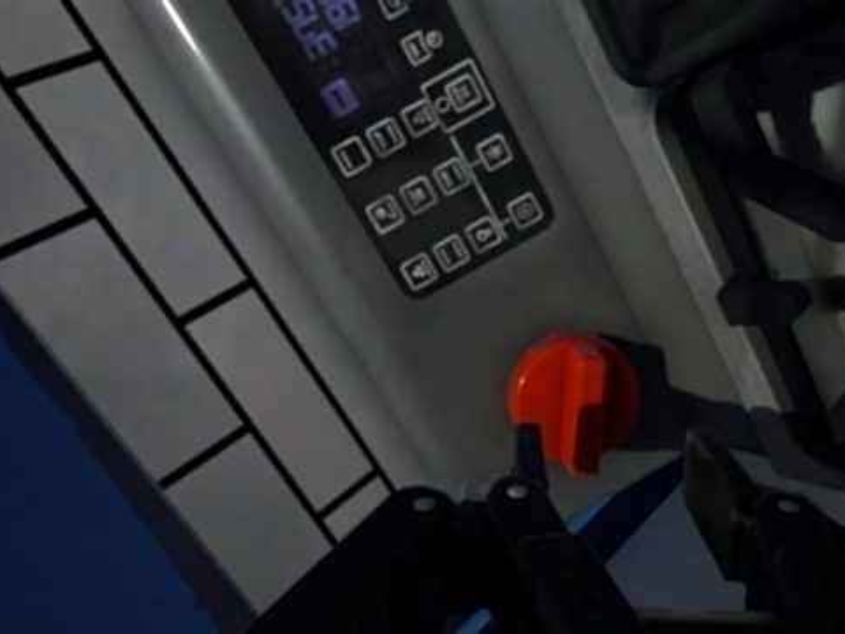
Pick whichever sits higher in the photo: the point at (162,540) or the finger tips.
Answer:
In the photo, the finger tips appear higher than the point at (162,540).
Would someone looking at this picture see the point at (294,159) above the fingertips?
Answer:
Yes.
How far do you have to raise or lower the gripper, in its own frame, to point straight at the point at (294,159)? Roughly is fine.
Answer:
Shift 3 inches up.
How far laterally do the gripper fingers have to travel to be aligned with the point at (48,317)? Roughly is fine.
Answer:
6 inches to the left, approximately.
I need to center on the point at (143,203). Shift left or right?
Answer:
From what I can see, left.
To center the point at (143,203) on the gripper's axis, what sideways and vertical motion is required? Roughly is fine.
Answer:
The gripper should go 6 inches to the left and 3 inches up.
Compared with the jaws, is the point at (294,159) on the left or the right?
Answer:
Confirmed: left.
